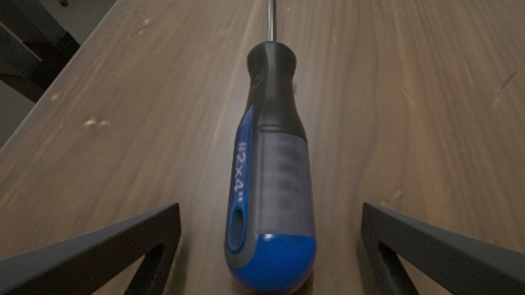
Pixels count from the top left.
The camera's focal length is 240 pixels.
> right of the claw: the point at (x=237, y=137)? Answer yes or no.
No.
> right of the claw: the point at (x=414, y=153)? Answer yes or no.
Yes.
> Would you say the end effector should go up or down, in its camera view, to point directly at the point at (x=237, y=137)? Tell me briefly.
Up, in its own frame.
> Question for the scene: gripper goes 2.9cm ahead in its facing direction — is the point at (x=237, y=137) still beyond it? Answer yes or no.
No.
> With 8cm more along my pointing direction, would I still be short of the point at (x=414, y=153)? Answer yes or no.
No.
